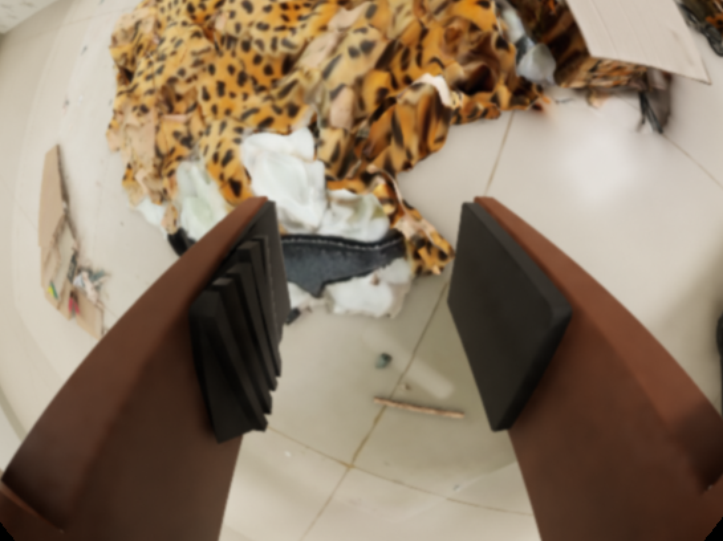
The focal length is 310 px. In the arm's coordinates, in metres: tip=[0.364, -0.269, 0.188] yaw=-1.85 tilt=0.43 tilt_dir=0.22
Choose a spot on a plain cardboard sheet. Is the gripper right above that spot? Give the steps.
Plain cardboard sheet: pixel (620, 16)
Where the gripper would land: (413, 225)
Offset right in the image ≈ 0.232 m
Offset up in the image ≈ 0.227 m
Image right, in the arm's axes = (cos(yaw), sin(yaw)) = (cos(-1.85), sin(-1.85)) = (-0.276, -0.961)
Image up, in the arm's axes = (-sin(yaw), cos(yaw)) = (0.961, -0.276)
Move = offset right * image right + offset up * image up = 0.232 * (-0.276, -0.961) + 0.227 * (0.961, -0.276) = (0.154, -0.286) m
New position = tip + move = (0.364, -0.269) + (0.154, -0.286) = (0.518, -0.555) m
Distance to move = sqrt(0.154^2 + (-0.286)^2) = 0.325 m
Lined up (within 0.02 m)? 0.325 >= 0.02, so no
